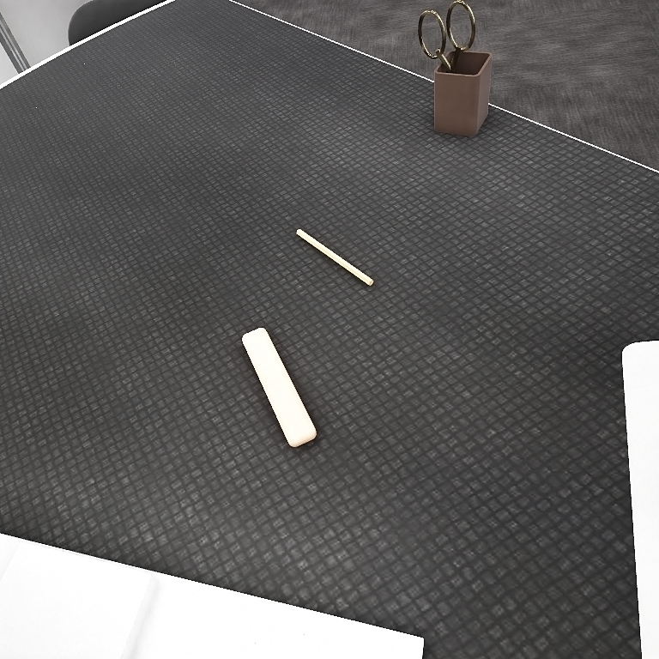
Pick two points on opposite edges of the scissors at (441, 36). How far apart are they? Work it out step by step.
Real size ≈ 5.4 cm
Edges: (418, 36), (474, 36)
Size in the image = 474 - 418 = 56 px
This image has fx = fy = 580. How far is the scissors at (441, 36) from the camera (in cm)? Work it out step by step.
Distance = focal length * real size / size in the image = 580 * 5.4 / 56 = 55.9 cm
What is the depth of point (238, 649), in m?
0.340
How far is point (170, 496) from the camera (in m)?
0.419
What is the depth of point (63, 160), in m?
0.748
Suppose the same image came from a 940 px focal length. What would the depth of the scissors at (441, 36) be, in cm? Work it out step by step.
Distance = focal length * real size / size in the image = 940 * 5.4 / 56 = 90.6 cm
